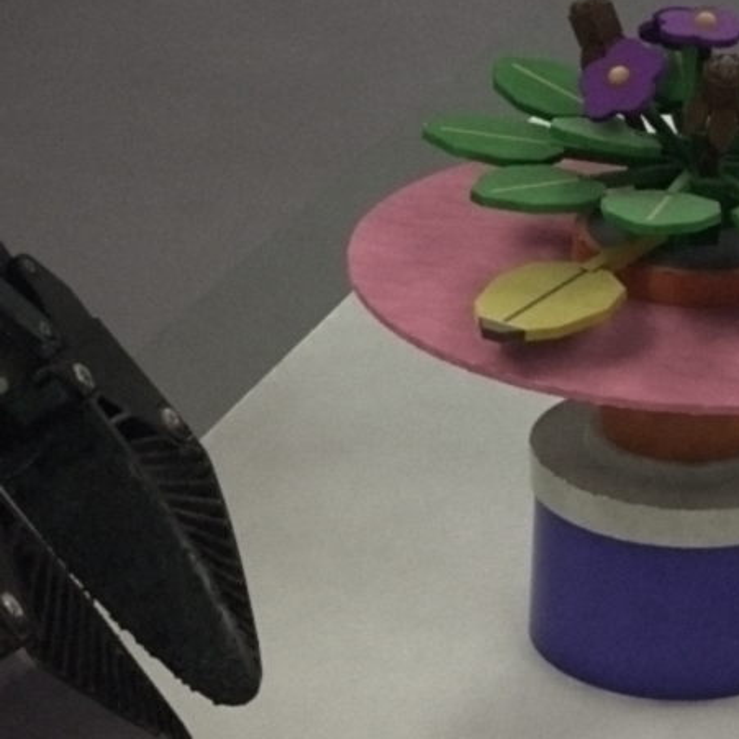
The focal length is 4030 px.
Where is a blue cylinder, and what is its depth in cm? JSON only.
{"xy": [713, 615], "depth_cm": 114.6}
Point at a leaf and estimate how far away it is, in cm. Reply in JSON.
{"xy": [531, 294], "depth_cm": 108.1}
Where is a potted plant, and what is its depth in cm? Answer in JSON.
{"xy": [734, 236], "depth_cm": 113.9}
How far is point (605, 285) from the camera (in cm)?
108.7
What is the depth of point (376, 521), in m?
1.256
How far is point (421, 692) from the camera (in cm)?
115.6
